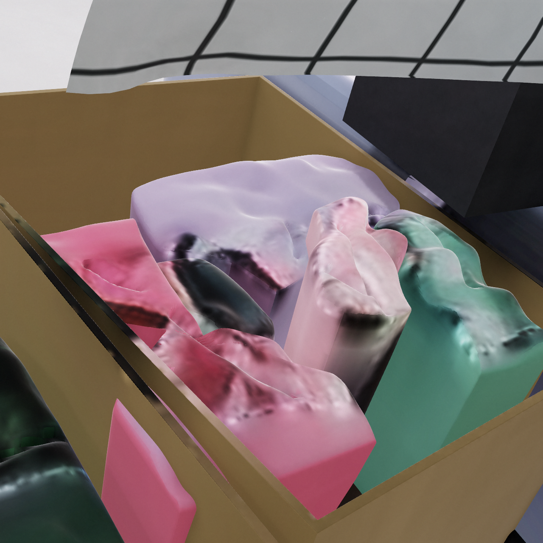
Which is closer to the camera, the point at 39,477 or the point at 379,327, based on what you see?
the point at 39,477

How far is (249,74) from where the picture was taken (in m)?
0.275

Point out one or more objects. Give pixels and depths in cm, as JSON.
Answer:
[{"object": "pale pink block", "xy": [358, 258], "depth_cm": 47.9}]

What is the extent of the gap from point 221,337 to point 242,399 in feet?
0.151

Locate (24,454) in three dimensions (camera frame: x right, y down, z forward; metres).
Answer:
(-0.112, 0.083, 0.366)

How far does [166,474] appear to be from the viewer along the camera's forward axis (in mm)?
361

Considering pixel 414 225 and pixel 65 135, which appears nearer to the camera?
pixel 414 225

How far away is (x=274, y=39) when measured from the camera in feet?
0.867

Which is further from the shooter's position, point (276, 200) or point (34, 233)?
point (276, 200)

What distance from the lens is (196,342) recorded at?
42.9 cm

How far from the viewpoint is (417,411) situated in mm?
506

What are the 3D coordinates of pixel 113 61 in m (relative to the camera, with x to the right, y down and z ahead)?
(-0.046, -0.061, 0.236)

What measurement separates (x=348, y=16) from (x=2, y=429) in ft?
0.803

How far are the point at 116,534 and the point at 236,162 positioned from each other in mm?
313

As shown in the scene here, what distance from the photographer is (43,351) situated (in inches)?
17.63

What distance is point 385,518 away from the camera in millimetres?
374

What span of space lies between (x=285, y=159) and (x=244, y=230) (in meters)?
0.115

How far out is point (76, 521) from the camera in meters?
0.346
